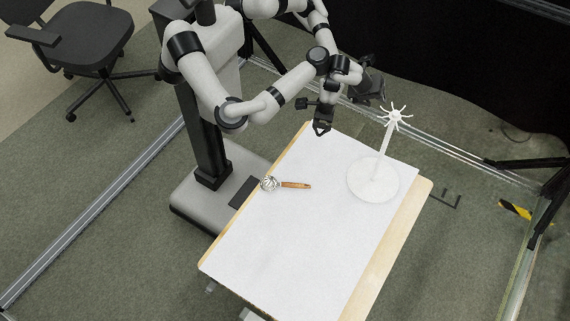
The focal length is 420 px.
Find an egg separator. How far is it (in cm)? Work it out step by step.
Pixel: (268, 182)
Opposite edges: (259, 183), (301, 183)
Apparent span = 301 − 259 = 42 px
Real span ≈ 16.6 cm
Distance from the camera = focal length × real span ÷ apparent span = 420 × 16.6 ÷ 42 = 166.0 cm
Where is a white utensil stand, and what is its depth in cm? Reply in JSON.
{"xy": [367, 174], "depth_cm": 170.4}
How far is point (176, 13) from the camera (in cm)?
128.4
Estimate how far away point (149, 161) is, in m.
2.43
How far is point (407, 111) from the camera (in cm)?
267.8
